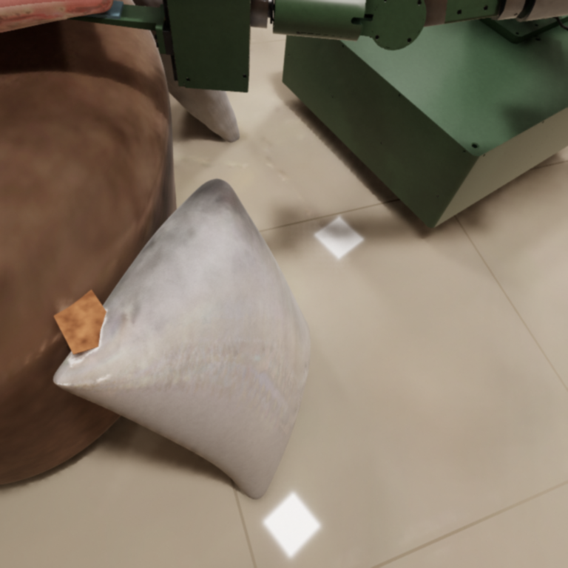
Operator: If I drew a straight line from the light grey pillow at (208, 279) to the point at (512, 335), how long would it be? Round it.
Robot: Between the light grey pillow at (208, 279) and the point at (512, 335), the distance is 26 inches.
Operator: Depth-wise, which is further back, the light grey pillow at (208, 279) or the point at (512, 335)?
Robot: From the camera's viewpoint, the farther of the light grey pillow at (208, 279) and the point at (512, 335) is the point at (512, 335).
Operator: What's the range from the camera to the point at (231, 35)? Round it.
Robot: Relative to the camera, the point at (231, 35) sits at a depth of 16 inches.
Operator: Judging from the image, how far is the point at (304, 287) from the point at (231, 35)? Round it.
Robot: The direct distance between the point at (304, 287) and the point at (231, 35) works out to 20 inches.
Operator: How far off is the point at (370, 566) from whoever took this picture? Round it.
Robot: The distance between the lens and the point at (370, 566) is 24 inches.
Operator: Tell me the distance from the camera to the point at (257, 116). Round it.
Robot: The estimated depth of the point at (257, 116) from the camera is 41 inches.
